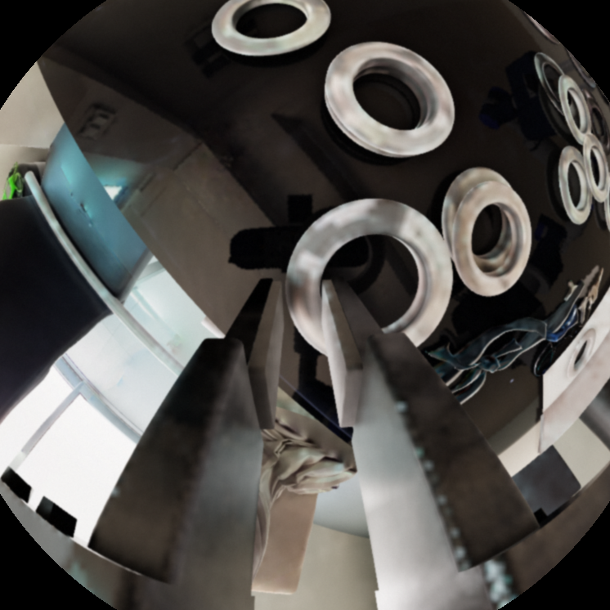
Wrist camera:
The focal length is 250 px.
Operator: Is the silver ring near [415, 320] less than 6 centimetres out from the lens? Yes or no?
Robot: no
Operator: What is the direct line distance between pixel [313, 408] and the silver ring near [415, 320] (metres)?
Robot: approximately 0.104 metres
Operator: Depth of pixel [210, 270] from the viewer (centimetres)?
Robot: approximately 12.8 centimetres
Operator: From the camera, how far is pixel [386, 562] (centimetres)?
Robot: approximately 2.0 centimetres
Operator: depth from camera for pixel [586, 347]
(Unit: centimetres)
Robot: approximately 16.0 centimetres
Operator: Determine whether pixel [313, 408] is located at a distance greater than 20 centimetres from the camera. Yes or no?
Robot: no
